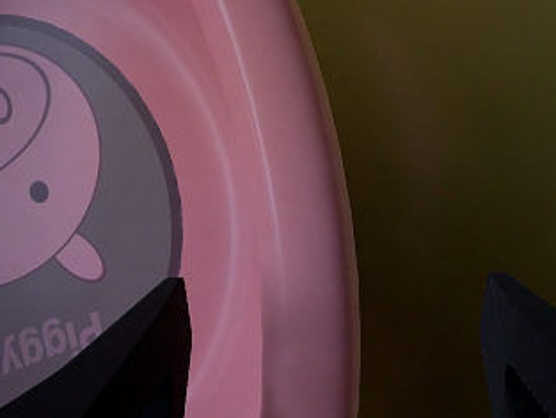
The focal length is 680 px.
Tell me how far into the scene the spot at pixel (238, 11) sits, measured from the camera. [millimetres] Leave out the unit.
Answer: 104
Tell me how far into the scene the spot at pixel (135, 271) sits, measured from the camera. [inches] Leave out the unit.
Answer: 9.9
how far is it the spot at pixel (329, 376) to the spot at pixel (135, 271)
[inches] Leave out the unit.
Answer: 6.1
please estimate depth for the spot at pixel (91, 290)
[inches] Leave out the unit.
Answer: 10.1
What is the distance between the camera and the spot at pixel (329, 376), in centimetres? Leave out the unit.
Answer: 10.8
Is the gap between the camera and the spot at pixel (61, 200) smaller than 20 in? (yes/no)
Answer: yes
